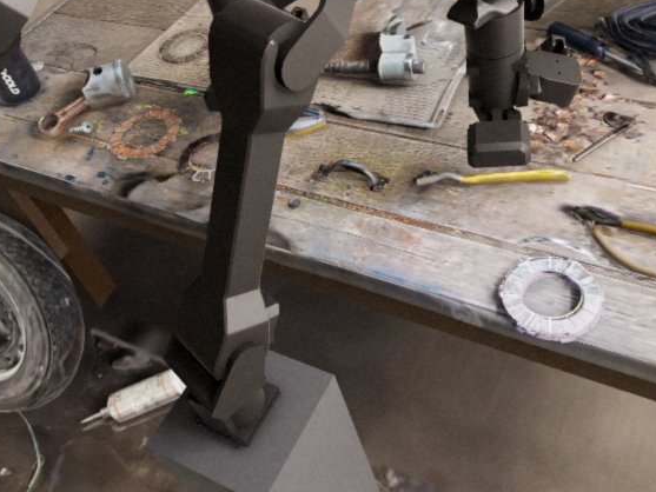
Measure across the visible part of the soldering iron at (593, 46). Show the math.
Physical size ≈ 13.3 cm
Opposite edges: (548, 28), (634, 64)
Size in the image = √((634 − 548)² + (64 − 28)²) = 93 px
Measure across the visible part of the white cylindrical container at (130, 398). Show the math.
Physical size ≈ 5.8 cm
Opposite edges: (125, 387), (137, 415)
Size in the image = √((137 − 125)² + (415 − 387)²) = 30 px
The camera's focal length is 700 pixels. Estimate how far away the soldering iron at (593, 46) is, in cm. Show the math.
Depth = focal length × physical size ÷ size in the image = 700 × 13.3 ÷ 93 = 100.1 cm
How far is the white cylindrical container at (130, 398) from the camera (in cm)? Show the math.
Depth = focal length × physical size ÷ size in the image = 700 × 5.8 ÷ 30 = 135.3 cm
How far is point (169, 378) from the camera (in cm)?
133.6
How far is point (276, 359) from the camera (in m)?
0.73
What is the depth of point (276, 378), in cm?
71.3
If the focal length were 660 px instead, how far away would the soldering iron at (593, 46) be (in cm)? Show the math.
Depth = focal length × physical size ÷ size in the image = 660 × 13.3 ÷ 93 = 94.4 cm
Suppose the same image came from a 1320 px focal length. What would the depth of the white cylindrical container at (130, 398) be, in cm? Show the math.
Depth = focal length × physical size ÷ size in the image = 1320 × 5.8 ÷ 30 = 255.2 cm
